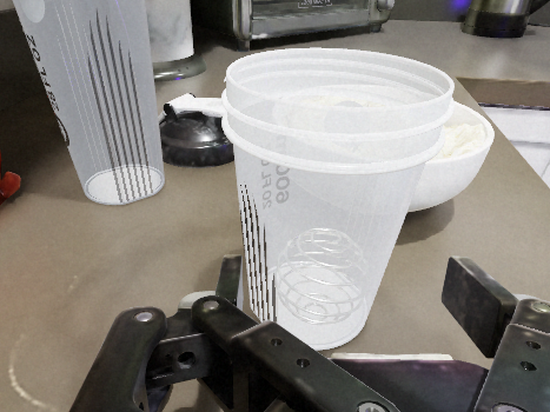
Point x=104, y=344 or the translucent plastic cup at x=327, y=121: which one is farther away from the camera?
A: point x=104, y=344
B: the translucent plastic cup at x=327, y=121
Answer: B
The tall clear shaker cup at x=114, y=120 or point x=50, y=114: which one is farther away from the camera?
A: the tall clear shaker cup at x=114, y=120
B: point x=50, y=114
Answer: B
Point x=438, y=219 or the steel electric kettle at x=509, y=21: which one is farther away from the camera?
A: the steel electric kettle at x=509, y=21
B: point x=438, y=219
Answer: A
